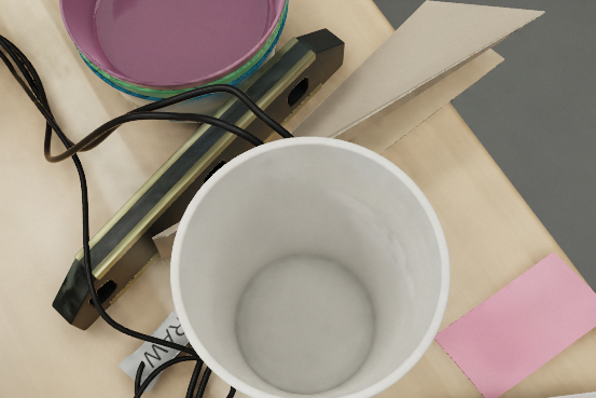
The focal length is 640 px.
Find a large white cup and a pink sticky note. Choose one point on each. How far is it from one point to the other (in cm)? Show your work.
Large white cup: at (335, 254), depth: about 33.8 cm
Pink sticky note: at (513, 334), depth: about 33.6 cm
Gap across the image: about 10.2 cm
Depth gap = 33.8 - 33.6 = 0.2 cm
Straight-line distance = sqrt(gap across the image^2 + depth gap^2) = sqrt(10.2^2 + 0.2^2) = 10.2 cm
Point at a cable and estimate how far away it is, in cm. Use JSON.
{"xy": [233, 90], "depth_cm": 27.7}
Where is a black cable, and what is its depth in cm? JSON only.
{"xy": [249, 135], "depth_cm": 26.6}
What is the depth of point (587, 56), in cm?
150.3
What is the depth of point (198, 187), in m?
0.34
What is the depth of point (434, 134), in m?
0.37
